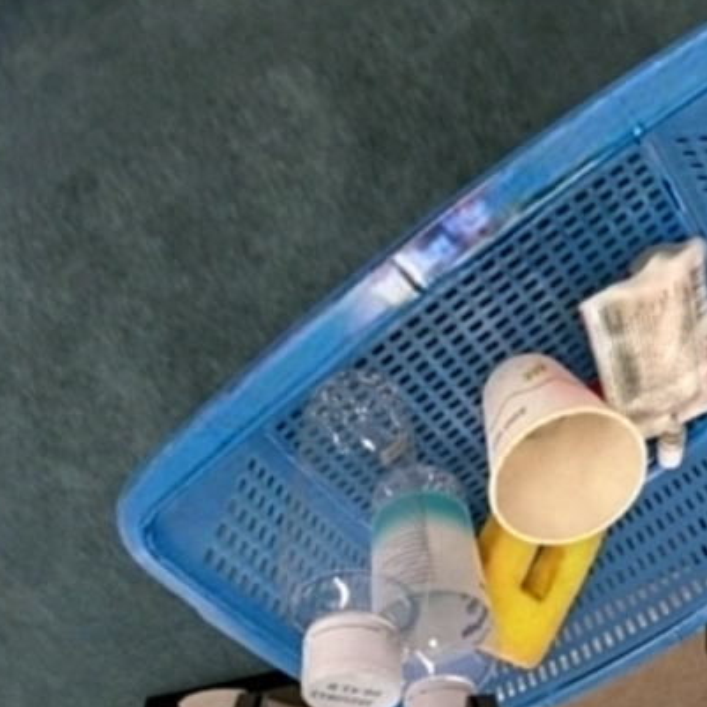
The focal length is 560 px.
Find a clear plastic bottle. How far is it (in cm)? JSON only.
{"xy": [355, 439], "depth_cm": 22.1}
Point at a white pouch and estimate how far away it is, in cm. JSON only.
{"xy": [662, 318], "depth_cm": 24.5}
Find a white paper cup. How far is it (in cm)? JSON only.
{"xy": [545, 455], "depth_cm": 29.1}
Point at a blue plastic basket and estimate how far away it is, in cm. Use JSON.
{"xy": [491, 215], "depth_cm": 15.8}
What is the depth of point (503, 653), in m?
0.285
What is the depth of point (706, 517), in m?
0.284
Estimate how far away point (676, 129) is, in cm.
20.9
